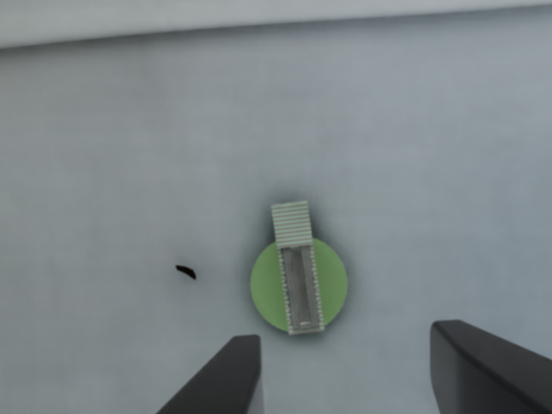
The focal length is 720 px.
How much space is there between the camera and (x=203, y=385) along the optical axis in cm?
8.5

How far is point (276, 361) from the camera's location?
19.6 cm

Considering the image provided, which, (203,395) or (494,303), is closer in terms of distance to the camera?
(203,395)

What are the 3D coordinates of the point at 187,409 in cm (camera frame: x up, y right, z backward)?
(-2.2, -1.0, -7.8)

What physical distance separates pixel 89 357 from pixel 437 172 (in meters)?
0.107

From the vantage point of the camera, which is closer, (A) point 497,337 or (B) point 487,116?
(A) point 497,337

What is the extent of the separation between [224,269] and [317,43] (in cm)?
6.7

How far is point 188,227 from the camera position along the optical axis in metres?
0.197

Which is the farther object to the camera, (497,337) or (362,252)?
(362,252)

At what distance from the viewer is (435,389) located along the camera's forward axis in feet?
0.347

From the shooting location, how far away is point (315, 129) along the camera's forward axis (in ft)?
0.647

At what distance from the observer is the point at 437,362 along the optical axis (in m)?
0.103

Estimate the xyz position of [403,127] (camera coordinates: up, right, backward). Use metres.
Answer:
(0.022, 0.035, -0.196)

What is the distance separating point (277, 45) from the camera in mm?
198

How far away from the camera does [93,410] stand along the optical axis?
7.75 inches

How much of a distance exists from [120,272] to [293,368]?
5.4 centimetres

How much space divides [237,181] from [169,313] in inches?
1.60
